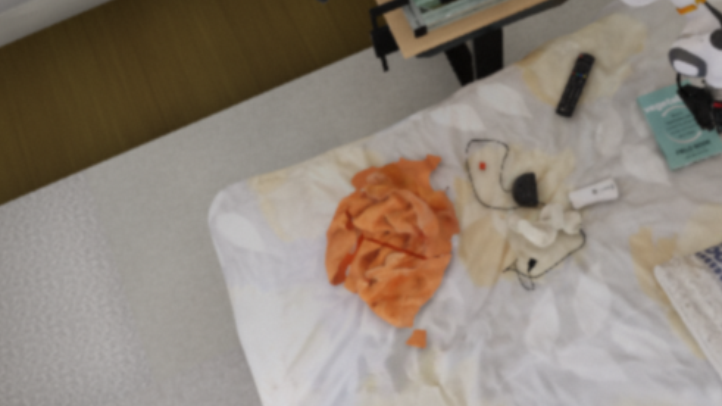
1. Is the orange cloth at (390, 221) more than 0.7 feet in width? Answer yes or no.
yes
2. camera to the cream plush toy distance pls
About 6.3 feet.
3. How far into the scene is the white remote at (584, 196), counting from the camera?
It's roughly 6.6 feet from the lens.
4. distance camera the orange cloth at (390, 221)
6.1 feet or so.
